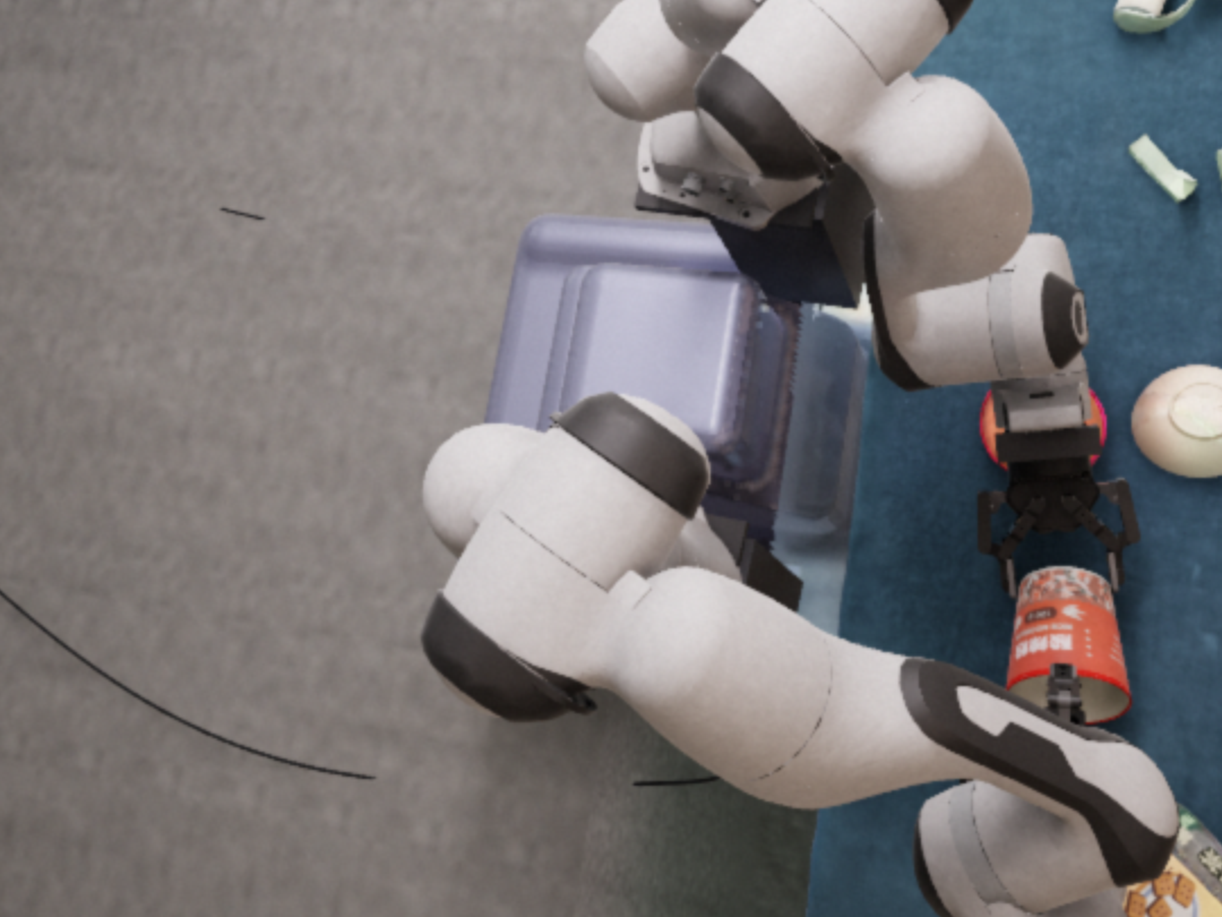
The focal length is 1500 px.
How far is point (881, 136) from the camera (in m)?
1.047
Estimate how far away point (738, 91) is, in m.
1.034
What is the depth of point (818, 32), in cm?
102.2
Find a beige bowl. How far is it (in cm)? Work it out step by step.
Position in the image: (1200, 442)
Endpoints: (1198, 365), (1198, 477)
Apparent size = 477 − 365 = 112 px
Actual size ≈ 10.8 cm
Distance = focal length × actual size ÷ apparent size = 1500 × 10.8 ÷ 112 = 144.6 cm
